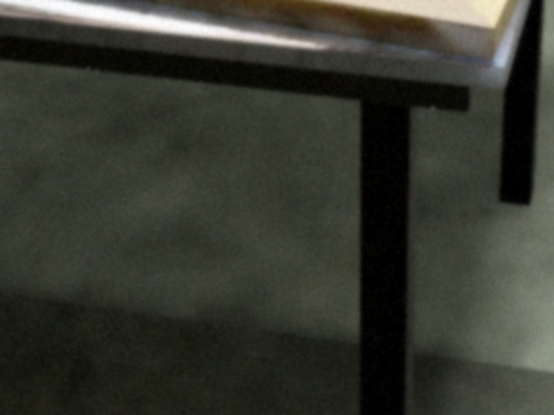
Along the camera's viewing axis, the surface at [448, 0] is 1.53m out.
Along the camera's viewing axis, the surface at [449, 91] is 1.58m out.
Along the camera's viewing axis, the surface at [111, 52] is 1.63m out.
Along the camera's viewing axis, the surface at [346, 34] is 1.54m out.
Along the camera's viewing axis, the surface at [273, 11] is 1.55m out.
